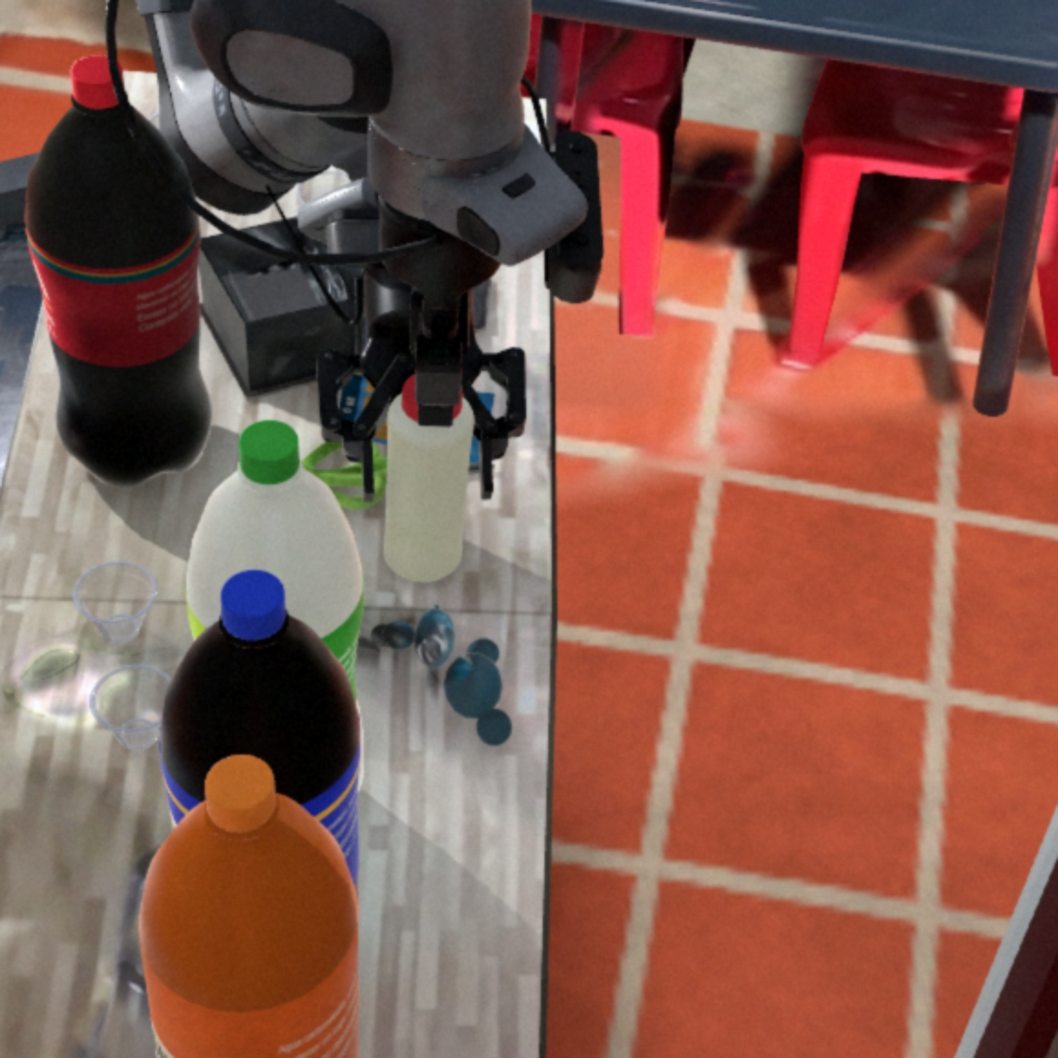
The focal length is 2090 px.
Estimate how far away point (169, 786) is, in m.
1.071
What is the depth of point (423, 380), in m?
1.258
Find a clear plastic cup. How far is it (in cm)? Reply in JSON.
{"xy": [136, 687], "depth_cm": 132.9}
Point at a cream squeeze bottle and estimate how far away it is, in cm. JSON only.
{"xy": [424, 516], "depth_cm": 140.1}
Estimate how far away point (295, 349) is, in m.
1.542
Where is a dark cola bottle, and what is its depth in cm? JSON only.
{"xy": [92, 185], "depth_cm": 127.7}
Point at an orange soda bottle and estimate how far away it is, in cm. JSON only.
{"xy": [262, 892], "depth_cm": 94.8}
